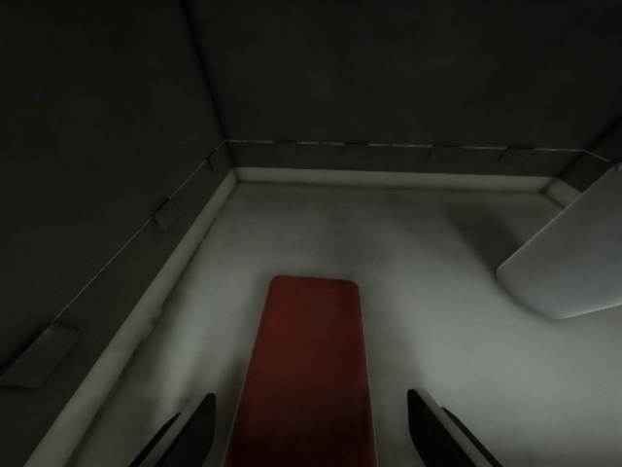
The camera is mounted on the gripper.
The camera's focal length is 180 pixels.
**Question:** Let me know the depth of point (x=196, y=73).
Options: 0.178 m | 0.280 m | 0.113 m | 0.072 m
**Answer:** 0.178 m

**Question:** Please estimate how far point (x=498, y=285) lies from point (x=85, y=346).
Options: 0.298 m | 0.167 m | 0.093 m
**Answer:** 0.298 m

**Question:** the camera and point (x=85, y=346) less than 0.2 m apart?
Options: Yes | No
**Answer:** Yes

**Question:** Give me the range from the camera to point (x=518, y=277).
Options: 0.073 m | 0.212 m | 0.105 m | 0.149 m
**Answer:** 0.149 m

**Question:** Can you tell how far point (x=381, y=344) is from the camera?
Options: 0.132 m | 0.068 m
**Answer:** 0.132 m

